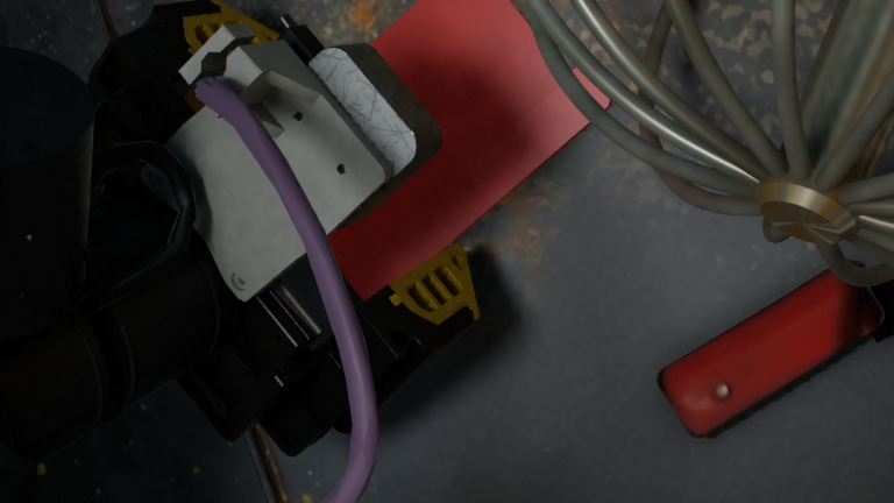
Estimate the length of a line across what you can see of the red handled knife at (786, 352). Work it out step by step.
Physical span ≈ 2.6 cm
Edges: (762, 308), (800, 378)
Span in pixels = √((800 - 762)² + (378 - 308)²) = 80 px
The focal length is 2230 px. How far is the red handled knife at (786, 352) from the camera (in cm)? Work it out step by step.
Depth = focal length · physical span / span in pixels = 2230 · 2.6 / 80 = 72.5 cm
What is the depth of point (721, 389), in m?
0.75
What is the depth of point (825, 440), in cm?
75.6
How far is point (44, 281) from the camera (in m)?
0.59
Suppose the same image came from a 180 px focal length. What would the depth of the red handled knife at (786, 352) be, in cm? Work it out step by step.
Depth = focal length · physical span / span in pixels = 180 · 2.6 / 80 = 5.8 cm
